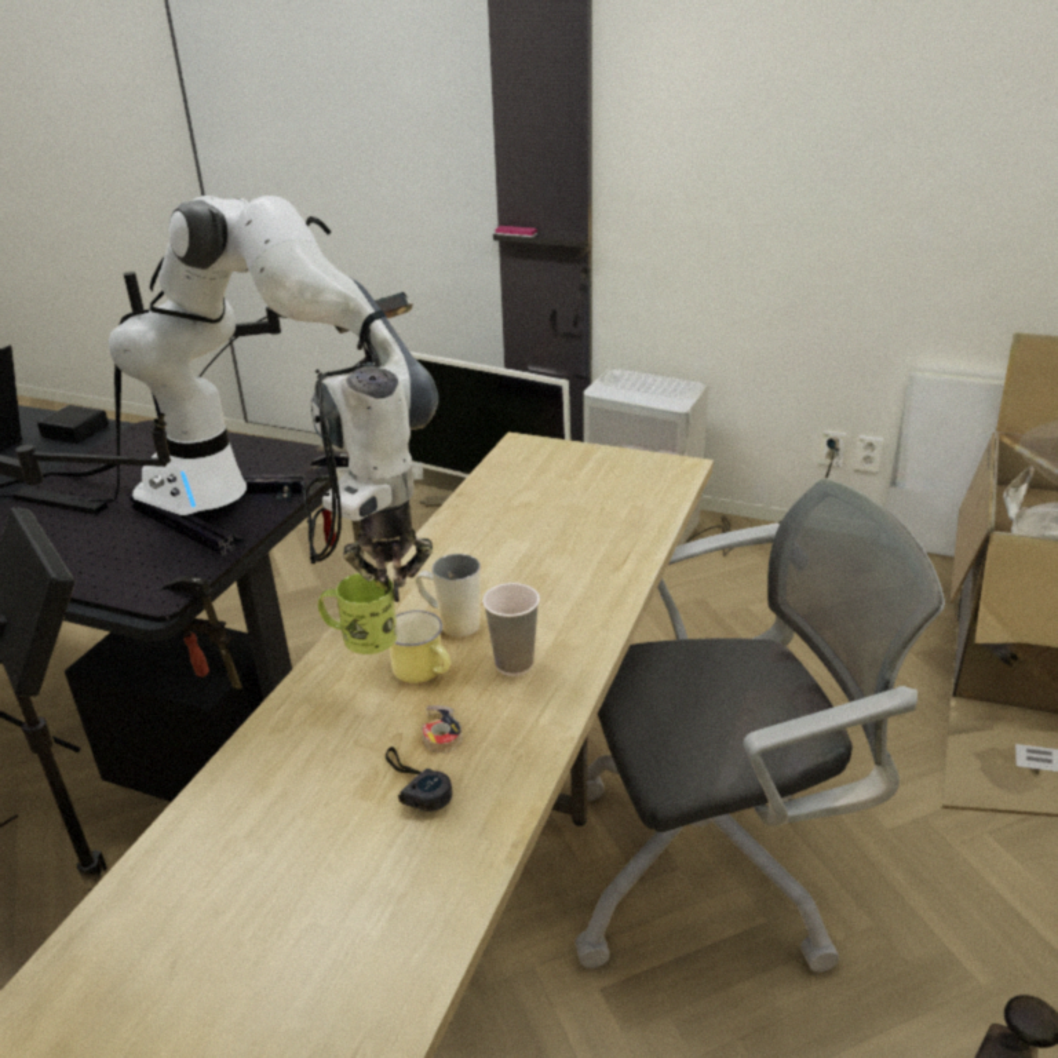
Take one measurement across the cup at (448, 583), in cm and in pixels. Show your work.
Real span ≈ 14.0 cm
Edge pixels: (448, 555), (448, 635)
Span in the image = 635 - 555 = 80 px
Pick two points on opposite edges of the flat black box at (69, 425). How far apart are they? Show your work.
Real span ≈ 13.9 cm
Edge pixels: (46, 438), (101, 410)
Span in the image = √((101 - 46)² + (438 - 410)²) = 62 px
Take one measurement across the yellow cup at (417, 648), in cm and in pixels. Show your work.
Real span ≈ 12.2 cm
Edge pixels: (409, 611), (425, 681)
Span in the image = √((425 - 409)² + (681 - 611)²) = 72 px
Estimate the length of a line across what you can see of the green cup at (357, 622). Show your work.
Real span ≈ 12.2 cm
Edge pixels: (353, 574), (361, 654)
Span in the image = √((361 - 353)² + (654 - 574)²) = 80 px
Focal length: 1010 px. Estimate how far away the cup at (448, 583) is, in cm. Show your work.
Depth = focal length × real span / span in the image = 1010 × 14.0 / 80 = 176.8 cm
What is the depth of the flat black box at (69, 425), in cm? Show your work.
Depth = focal length × real span / span in the image = 1010 × 13.9 / 62 = 226.4 cm
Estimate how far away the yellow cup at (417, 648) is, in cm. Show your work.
Depth = focal length × real span / span in the image = 1010 × 12.2 / 72 = 171.1 cm
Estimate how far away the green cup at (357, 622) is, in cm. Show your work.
Depth = focal length × real span / span in the image = 1010 × 12.2 / 80 = 154.0 cm
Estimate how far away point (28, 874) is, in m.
2.205
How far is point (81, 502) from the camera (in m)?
2.050
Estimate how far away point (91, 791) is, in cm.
241.5
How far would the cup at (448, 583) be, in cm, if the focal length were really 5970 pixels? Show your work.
Depth = focal length × real span / span in the image = 5970 × 14.0 / 80 = 1044.8 cm
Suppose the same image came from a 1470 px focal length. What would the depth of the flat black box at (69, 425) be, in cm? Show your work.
Depth = focal length × real span / span in the image = 1470 × 13.9 / 62 = 329.6 cm
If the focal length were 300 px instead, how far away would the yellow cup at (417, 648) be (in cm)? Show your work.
Depth = focal length × real span / span in the image = 300 × 12.2 / 72 = 50.8 cm
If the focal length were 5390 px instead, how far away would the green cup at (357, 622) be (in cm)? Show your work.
Depth = focal length × real span / span in the image = 5390 × 12.2 / 80 = 822.0 cm
